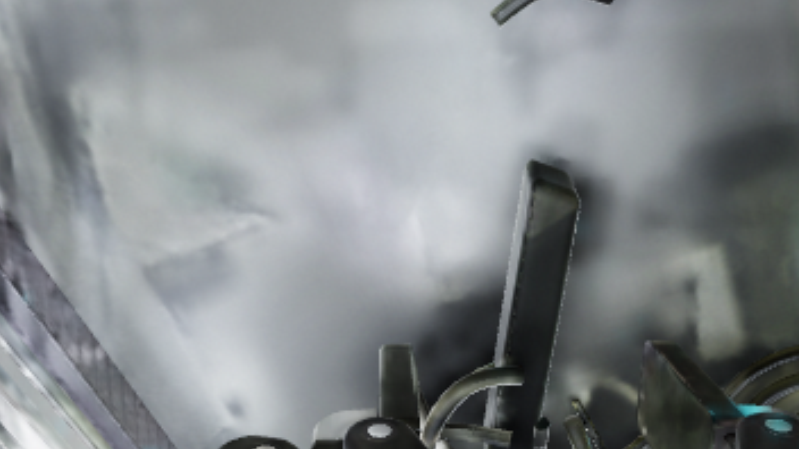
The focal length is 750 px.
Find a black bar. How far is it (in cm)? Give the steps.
Pixel: (545, 275)
Edge pixels: (502, 311), (558, 320)
Apparent size = sqrt((558 - 502)^2 + (320 - 311)^2) = 57 px
True size: about 2.1 cm
Distance = focal length * true size / apparent size = 750 * 2.1 / 57 = 27.6 cm
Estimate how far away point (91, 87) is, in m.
0.251
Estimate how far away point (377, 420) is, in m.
0.126
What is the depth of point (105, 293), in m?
0.293
